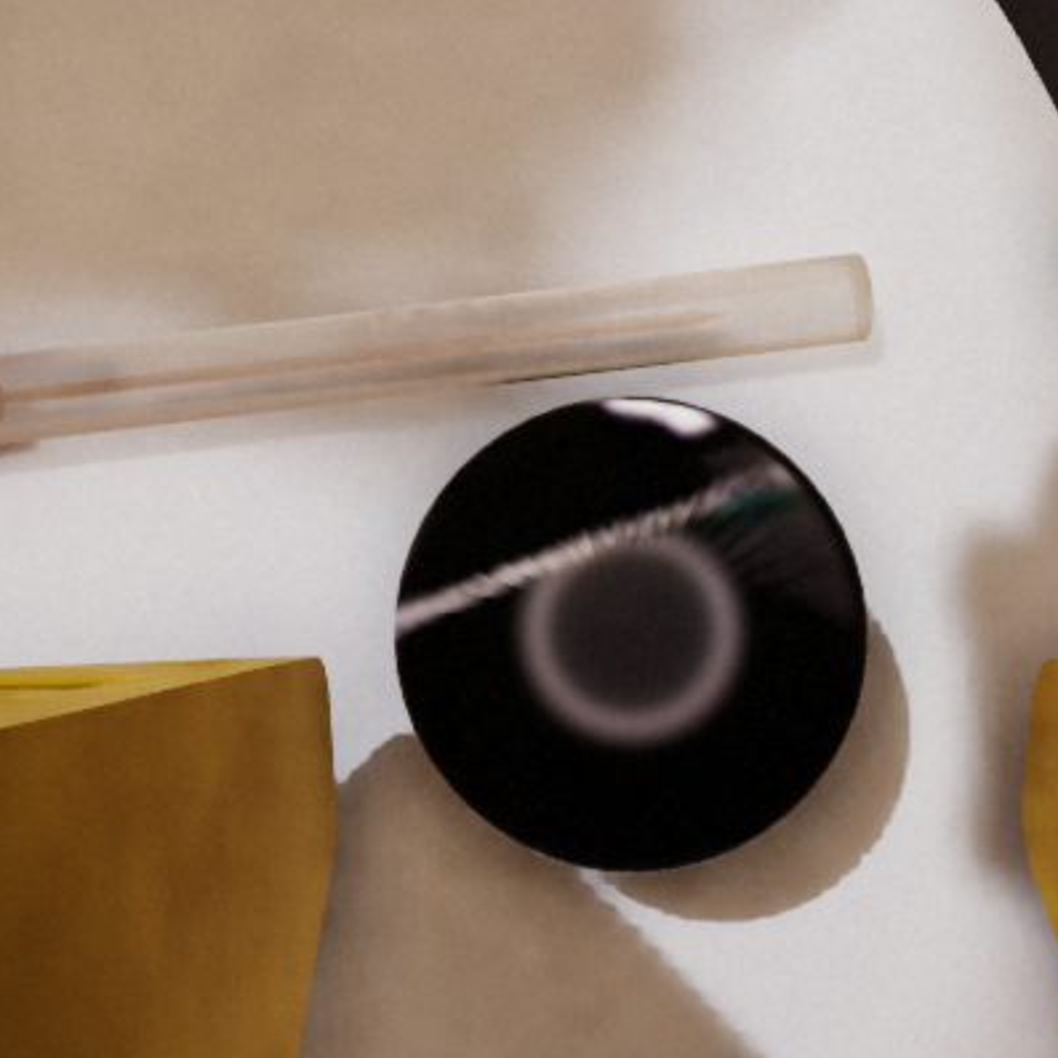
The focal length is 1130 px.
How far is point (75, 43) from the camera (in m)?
0.097
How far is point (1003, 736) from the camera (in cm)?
8.9
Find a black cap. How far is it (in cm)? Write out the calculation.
Position in the image: (654, 712)
Opposite edges: (462, 466), (799, 803)
Apparent size = √((799 - 462)² + (803 - 466)²) = 477 px
Actual size ≈ 3.0 cm
Depth = focal length · actual size / apparent size = 1130 · 3.0 / 477 = 7.1 cm
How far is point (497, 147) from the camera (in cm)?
9.5
